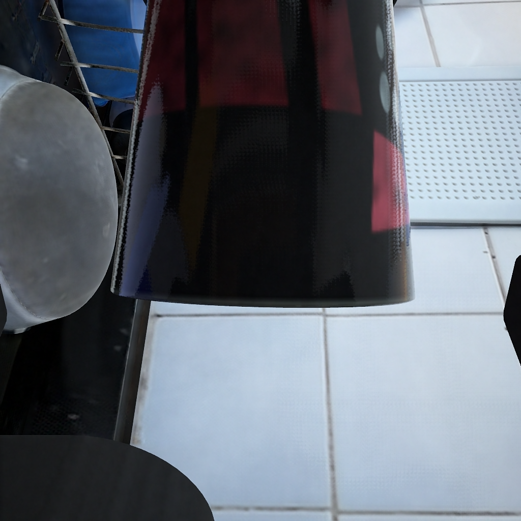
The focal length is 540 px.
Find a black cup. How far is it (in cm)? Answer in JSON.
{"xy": [323, 216], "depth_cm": 11.6}
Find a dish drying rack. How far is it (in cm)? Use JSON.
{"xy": [60, 21], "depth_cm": 35.2}
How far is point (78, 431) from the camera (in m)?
0.379
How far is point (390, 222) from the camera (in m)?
0.127
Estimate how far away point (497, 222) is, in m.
0.489
